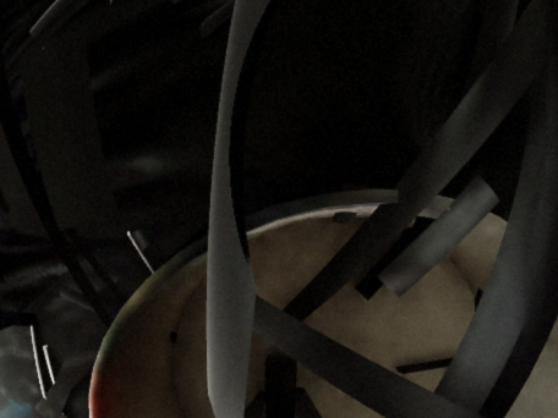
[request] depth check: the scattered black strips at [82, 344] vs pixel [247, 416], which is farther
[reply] The scattered black strips at [82, 344]
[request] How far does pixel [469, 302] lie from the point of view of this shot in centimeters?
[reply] 11.0 centimetres
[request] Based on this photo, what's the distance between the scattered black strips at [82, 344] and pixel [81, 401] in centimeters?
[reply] 4.4 centimetres
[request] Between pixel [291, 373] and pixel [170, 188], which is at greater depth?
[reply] Pixel [170, 188]
